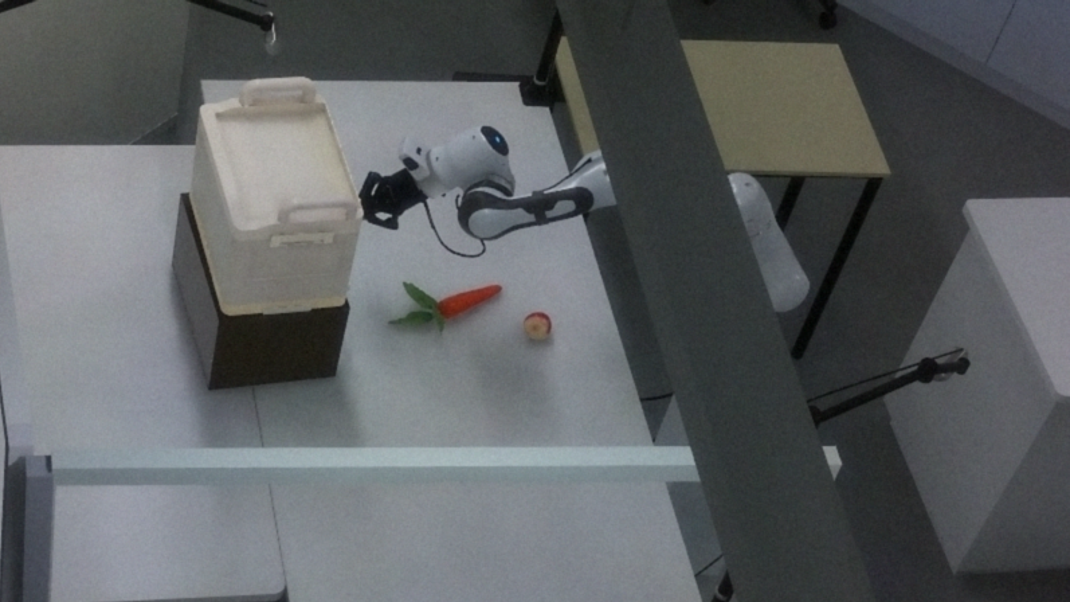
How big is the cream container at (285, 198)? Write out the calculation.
Real size ≈ 44.7 cm
Edge pixels: (243, 86), (306, 310)
Apparent size = √((306 − 243)² + (310 − 86)²) = 233 px
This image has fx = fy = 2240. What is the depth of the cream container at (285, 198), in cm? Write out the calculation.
Depth = focal length × real size ÷ apparent size = 2240 × 44.7 ÷ 233 = 429.7 cm
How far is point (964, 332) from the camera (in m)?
5.282
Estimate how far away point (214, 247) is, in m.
4.307
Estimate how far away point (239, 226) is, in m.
4.122
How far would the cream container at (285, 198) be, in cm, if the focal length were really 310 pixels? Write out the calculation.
Depth = focal length × real size ÷ apparent size = 310 × 44.7 ÷ 233 = 59.5 cm
